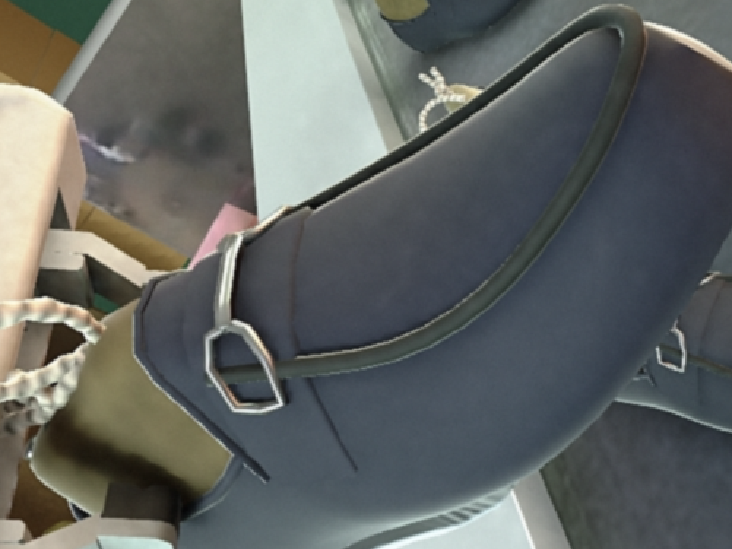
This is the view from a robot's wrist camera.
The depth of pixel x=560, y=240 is 7.0 in.
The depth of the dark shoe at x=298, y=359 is 8.2 in.
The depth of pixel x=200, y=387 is 8.8 in.
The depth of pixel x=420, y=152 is 8.8 in.
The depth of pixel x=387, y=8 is 43.6 in.
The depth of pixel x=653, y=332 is 7.2 in.
